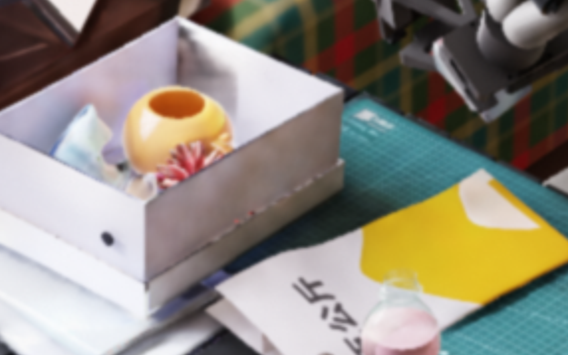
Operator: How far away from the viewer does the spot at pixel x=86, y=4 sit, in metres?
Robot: 3.02
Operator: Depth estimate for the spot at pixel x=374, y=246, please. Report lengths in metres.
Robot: 2.63
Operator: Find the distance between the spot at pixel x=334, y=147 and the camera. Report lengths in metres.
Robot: 2.71
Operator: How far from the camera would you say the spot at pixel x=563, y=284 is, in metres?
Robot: 2.62
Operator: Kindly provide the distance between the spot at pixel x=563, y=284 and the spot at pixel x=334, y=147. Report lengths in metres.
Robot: 0.25
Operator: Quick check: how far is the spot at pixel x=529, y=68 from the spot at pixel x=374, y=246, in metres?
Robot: 0.26
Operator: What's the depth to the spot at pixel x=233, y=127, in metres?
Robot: 2.73
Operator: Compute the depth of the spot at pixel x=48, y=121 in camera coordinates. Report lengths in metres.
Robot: 2.68
